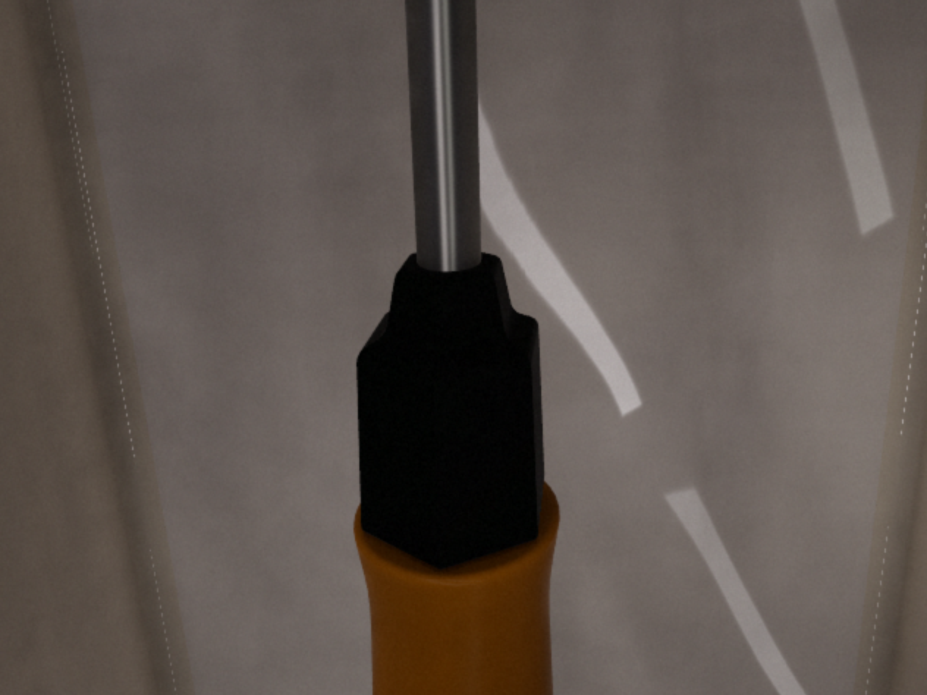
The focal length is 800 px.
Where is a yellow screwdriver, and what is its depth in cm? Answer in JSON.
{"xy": [443, 568], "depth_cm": 5.6}
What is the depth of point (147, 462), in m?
0.189
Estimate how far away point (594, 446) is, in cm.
18.7
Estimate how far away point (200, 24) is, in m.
0.160
